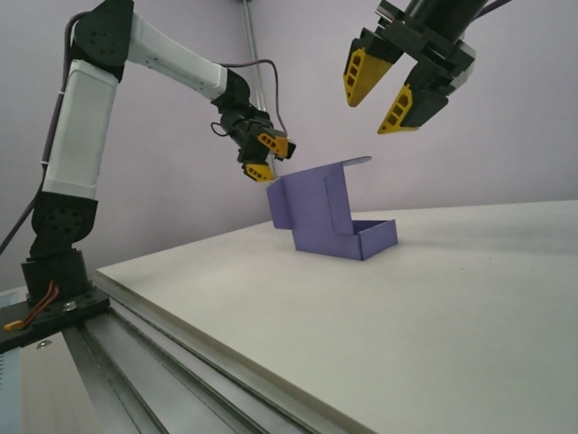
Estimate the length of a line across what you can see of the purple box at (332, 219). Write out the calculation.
Actual size ~ 14.4 cm
Edge pixels: (320, 166), (342, 258)
Size in the image = sqrt((342 - 320)**2 + (258 - 166)**2) = 95 px
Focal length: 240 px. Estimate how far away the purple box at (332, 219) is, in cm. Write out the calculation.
Depth = focal length * actual size / size in the image = 240 * 14.4 / 95 = 36.4 cm
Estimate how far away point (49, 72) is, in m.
0.570
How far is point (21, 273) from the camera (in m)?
0.523
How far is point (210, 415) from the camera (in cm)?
13.3
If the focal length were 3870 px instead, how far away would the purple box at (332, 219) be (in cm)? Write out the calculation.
Depth = focal length * actual size / size in the image = 3870 * 14.4 / 95 = 586.6 cm
